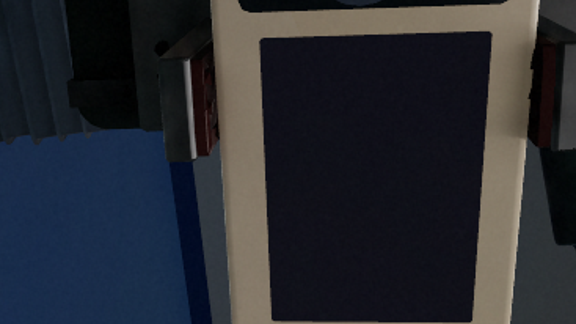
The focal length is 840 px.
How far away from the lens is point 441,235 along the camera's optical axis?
15.2cm

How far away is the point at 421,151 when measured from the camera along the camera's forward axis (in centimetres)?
14.6

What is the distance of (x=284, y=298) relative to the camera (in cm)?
15.8

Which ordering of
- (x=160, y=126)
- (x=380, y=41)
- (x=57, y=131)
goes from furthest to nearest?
(x=57, y=131), (x=160, y=126), (x=380, y=41)

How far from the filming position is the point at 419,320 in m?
0.158

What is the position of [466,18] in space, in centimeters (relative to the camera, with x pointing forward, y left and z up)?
(13.8, -2.8, 2.3)

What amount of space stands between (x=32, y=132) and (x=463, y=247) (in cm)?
49.2

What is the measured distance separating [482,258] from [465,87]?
0.032 meters

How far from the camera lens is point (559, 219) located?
618 millimetres

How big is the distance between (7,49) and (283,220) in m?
0.464

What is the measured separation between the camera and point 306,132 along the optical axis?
146 millimetres

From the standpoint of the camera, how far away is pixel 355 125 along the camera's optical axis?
145mm

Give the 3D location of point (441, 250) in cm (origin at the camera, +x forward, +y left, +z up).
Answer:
(15.3, -2.8, -1.6)

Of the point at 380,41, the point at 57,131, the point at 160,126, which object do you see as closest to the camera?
the point at 380,41

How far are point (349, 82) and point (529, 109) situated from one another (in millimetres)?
31

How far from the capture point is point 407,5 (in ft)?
0.450

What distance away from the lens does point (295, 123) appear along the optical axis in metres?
0.145

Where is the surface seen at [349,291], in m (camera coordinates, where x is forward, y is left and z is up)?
(0.157, -0.011, -0.024)

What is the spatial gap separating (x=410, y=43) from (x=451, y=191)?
2.7cm

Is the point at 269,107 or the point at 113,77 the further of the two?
the point at 113,77

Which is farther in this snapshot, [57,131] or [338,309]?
[57,131]
